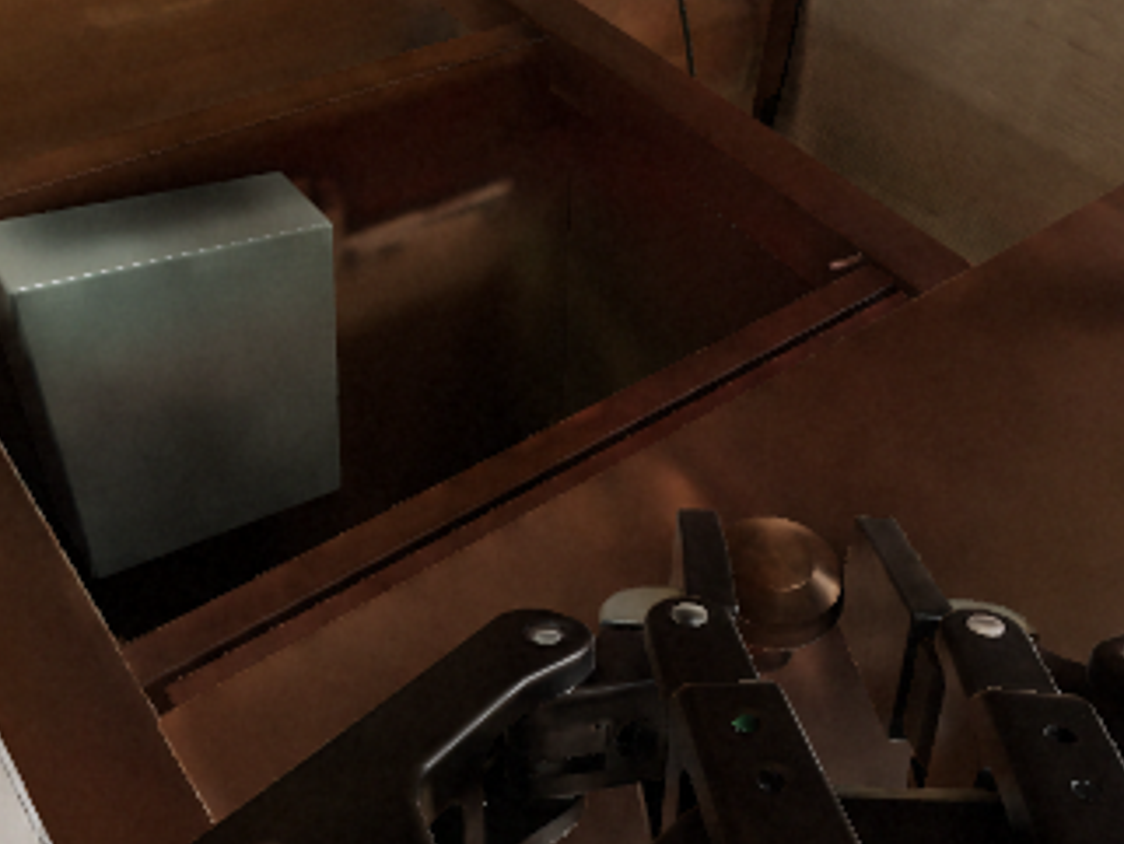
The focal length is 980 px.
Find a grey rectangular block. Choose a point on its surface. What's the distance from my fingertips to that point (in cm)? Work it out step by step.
Where the fingertips would meet: pixel (777, 565), depth ≈ 17.4 cm
Grey rectangular block: pixel (141, 299), depth ≈ 48.0 cm
Forward = object depth - fingertip depth = 48.0 - 17.4 = 30.6 cm
Right of the fingertips ≈ -27.0 cm
Down from the fingertips ≈ -11.8 cm
Distance = √(forward² + right² + down²) = √(30.6² + (-27.0)² + (-11.8)²) = 42.5 cm
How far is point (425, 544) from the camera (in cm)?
36.8
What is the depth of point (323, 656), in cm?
17.0
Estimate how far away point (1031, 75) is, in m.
0.719
